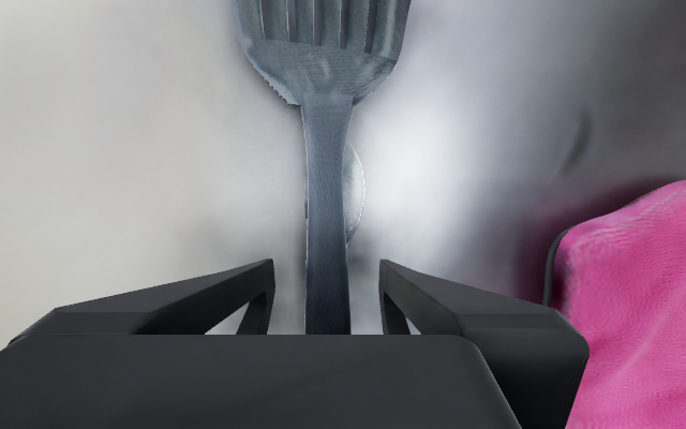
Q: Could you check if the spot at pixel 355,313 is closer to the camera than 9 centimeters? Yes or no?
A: No.
